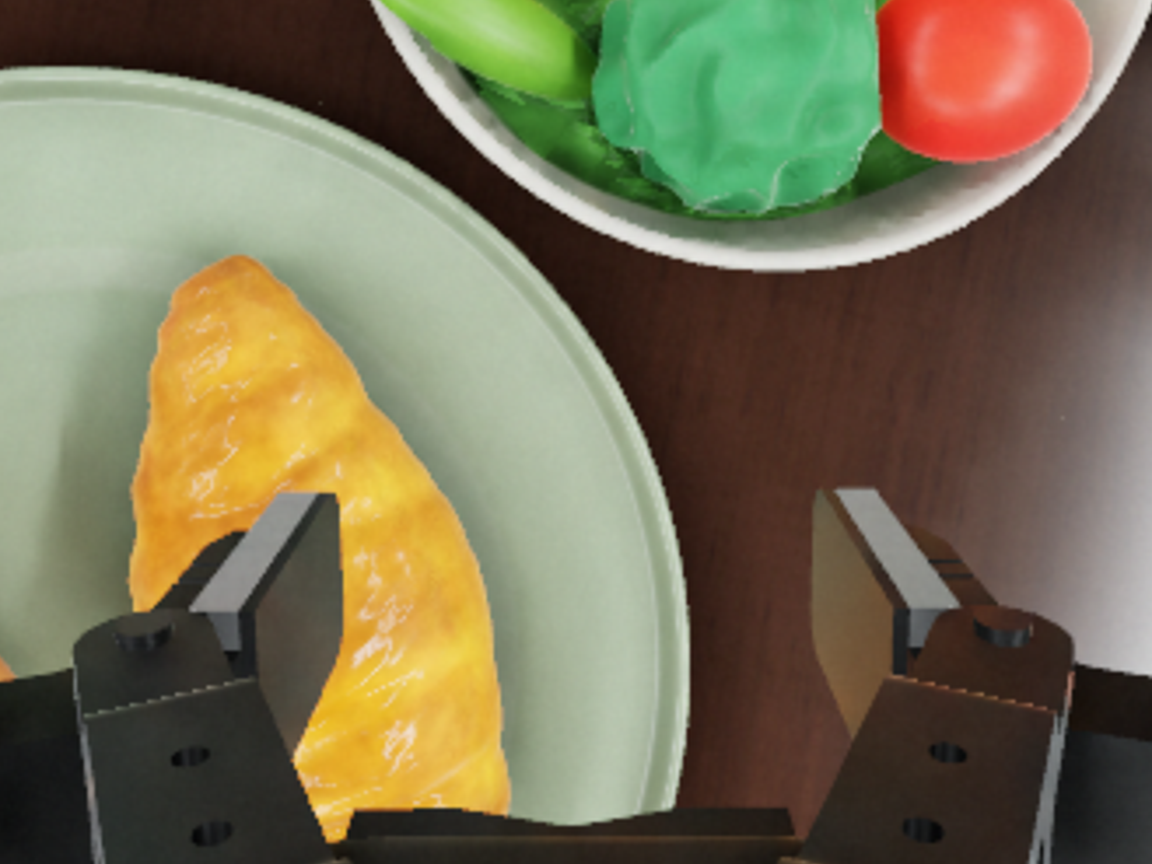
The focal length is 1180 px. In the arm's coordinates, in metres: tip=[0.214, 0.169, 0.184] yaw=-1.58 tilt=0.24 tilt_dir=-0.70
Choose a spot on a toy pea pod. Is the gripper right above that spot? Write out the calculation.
Toy pea pod: pixel (488, 47)
Spot straight below the gripper: (499, 446)
Gap right in the picture ≈ -0.006 m
Gap up in the picture ≈ 0.081 m
Picture right, in the arm's axes = (cos(yaw), sin(yaw)) = (cos(-1.58), sin(-1.58)) = (-0.009, -1.000)
Picture up, in the arm's axes = (-sin(yaw), cos(yaw)) = (1.000, -0.009)
Move = gap right × picture right + gap up × picture up = -0.006 × (-0.009, -1.000) + 0.081 × (1.000, -0.009) = (0.081, 0.005) m
Goal = tip + move = (0.214, 0.169) + (0.081, 0.005) = (0.295, 0.174) m
Distance to move = √(0.081² + 0.005²) = 0.081 m
Lined up (within 0.02 m)? 0.081 ≥ 0.02, so no
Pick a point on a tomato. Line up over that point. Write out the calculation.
Tomato: pixel (996, 82)
Spot straight below the gripper: (499, 446)
Gap right in the picture ≈ 0.088 m
Gap up in the picture ≈ 0.074 m
Picture right, in the arm's axes = (cos(yaw), sin(yaw)) = (cos(-1.58), sin(-1.58)) = (-0.009, -1.000)
Picture up, in the arm's axes = (-sin(yaw), cos(yaw)) = (1.000, -0.009)
Move = gap right × picture right + gap up × picture up = 0.088 × (-0.009, -1.000) + 0.074 × (1.000, -0.009) = (0.073, -0.089) m
Goal = tip + move = (0.214, 0.169) + (0.073, -0.089) = (0.287, 0.080) m
Distance to move = √(0.073² + (-0.089)²) = 0.115 m
Lined up before moving (within 0.02 m)? 0.115 ≥ 0.02, so no
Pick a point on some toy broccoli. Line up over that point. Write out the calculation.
Toy broccoli: pixel (705, 33)
Spot straight below the gripper: (499, 446)
Gap right in the picture ≈ 0.032 m
Gap up in the picture ≈ 0.081 m
Picture right, in the arm's axes = (cos(yaw), sin(yaw)) = (cos(-1.58), sin(-1.58)) = (-0.009, -1.000)
Picture up, in the arm's axes = (-sin(yaw), cos(yaw)) = (1.000, -0.009)
Move = gap right × picture right + gap up × picture up = 0.032 × (-0.009, -1.000) + 0.081 × (1.000, -0.009) = (0.081, -0.033) m
Goal = tip + move = (0.214, 0.169) + (0.081, -0.033) = (0.295, 0.136) m
Distance to move = √(0.081² + (-0.033)²) = 0.087 m
Lined up before moving (within 0.02 m)? 0.087 ≥ 0.02, so no
